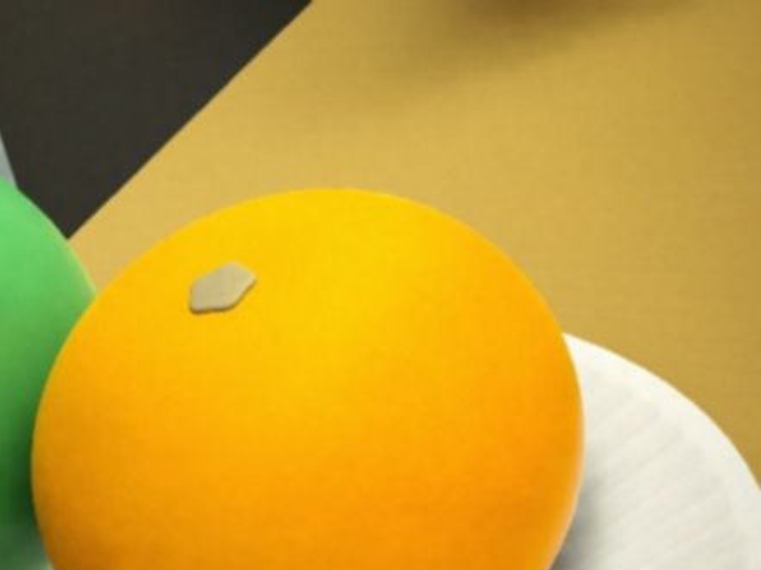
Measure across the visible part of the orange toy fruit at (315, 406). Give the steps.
True span ≈ 7.4 cm
Endpoints: (39, 406), (582, 406)
Apparent span = 582 − 39 = 543 px
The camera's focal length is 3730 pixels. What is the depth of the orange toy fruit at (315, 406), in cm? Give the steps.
Distance from the camera = focal length × true span / apparent span = 3730 × 7.4 / 543 = 50.8 cm
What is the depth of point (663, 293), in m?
0.606
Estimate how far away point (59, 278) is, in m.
0.542
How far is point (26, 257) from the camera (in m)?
0.538
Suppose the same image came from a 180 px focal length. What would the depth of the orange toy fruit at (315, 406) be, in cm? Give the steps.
Distance from the camera = focal length × true span / apparent span = 180 × 7.4 / 543 = 2.5 cm
